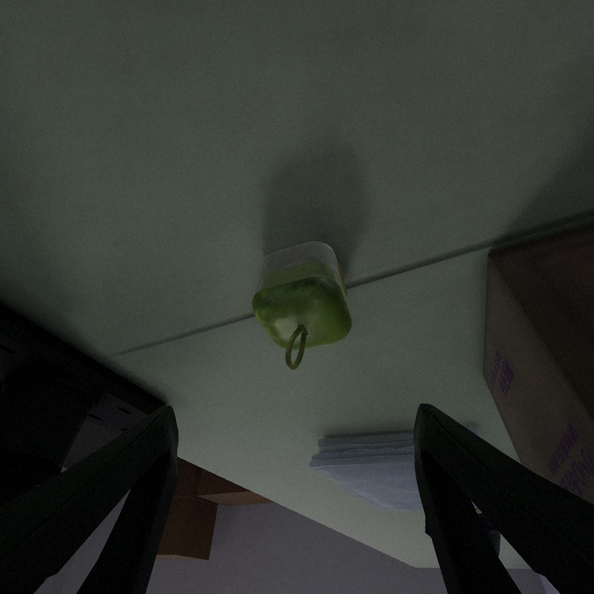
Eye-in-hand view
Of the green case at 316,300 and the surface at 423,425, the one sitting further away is the green case at 316,300.
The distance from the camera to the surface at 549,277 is 15 centimeters.
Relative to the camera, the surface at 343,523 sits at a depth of 80 centimeters.
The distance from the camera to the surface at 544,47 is 11 centimeters.
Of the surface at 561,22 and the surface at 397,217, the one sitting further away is the surface at 397,217.
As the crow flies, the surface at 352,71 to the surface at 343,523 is 96 centimeters.
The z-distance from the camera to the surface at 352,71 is 12 centimeters.
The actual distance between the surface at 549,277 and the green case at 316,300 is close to 11 centimeters.
